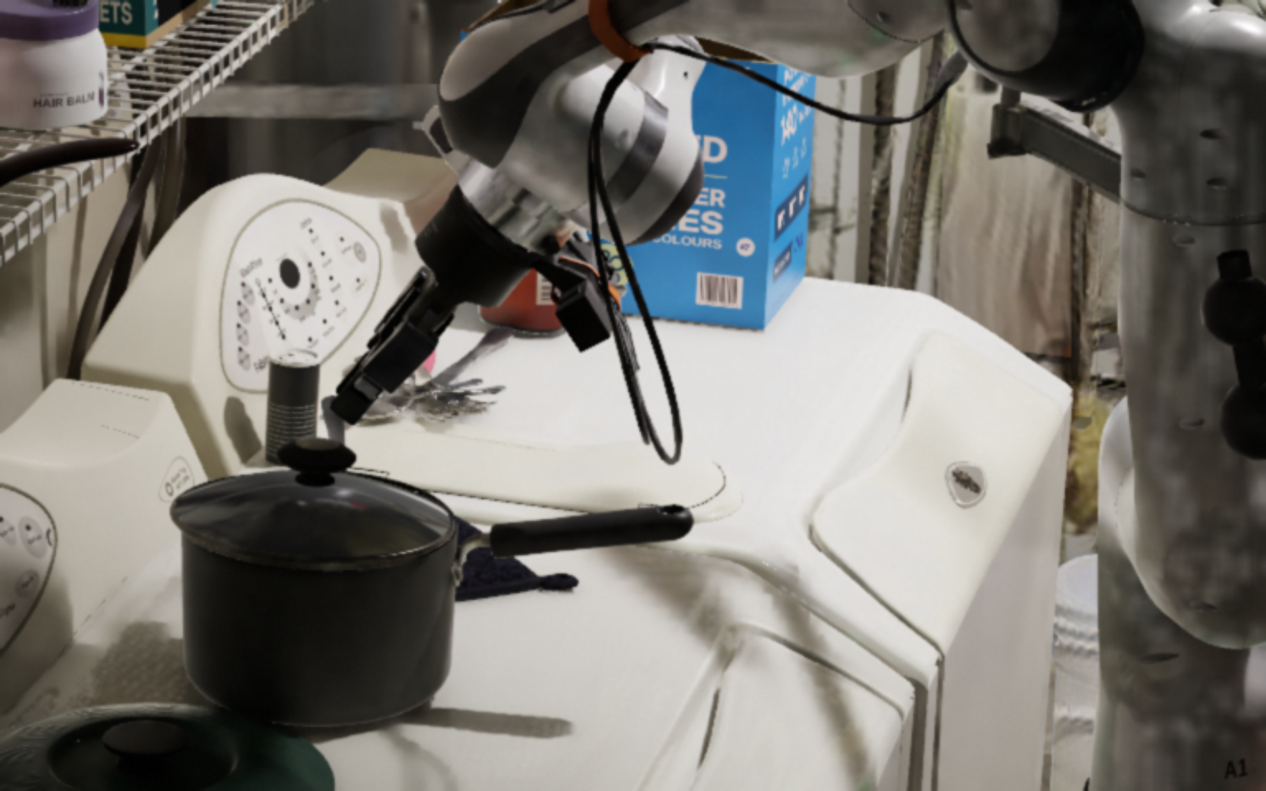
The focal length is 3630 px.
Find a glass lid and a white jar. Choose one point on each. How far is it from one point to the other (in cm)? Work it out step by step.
Glass lid: at (384, 524), depth ≈ 241.5 cm
White jar: at (79, 63), depth ≈ 262.5 cm
Offset in the image plane ≈ 40.1 cm
Depth offset = 262.5 - 241.5 = 21.0 cm
Distance = sqrt(offset in the image plane^2 + depth offset^2) = sqrt(40.1^2 + 21.0^2) = 45.3 cm
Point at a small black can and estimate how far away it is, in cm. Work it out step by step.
Position in the image: (284, 391)
Opposite edges: (267, 405), (317, 408)
Span in pixels = sqrt((317 - 267)^2 + (408 - 405)^2) = 50 px
Physical span ≈ 4.0 cm
Depth = focal length * physical span / span in pixels = 3630 * 4.0 / 50 = 290.4 cm
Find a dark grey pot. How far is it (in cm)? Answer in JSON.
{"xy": [396, 640], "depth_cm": 241.9}
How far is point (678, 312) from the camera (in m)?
3.247
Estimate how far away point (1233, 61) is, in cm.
205.1
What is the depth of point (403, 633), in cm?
242.1
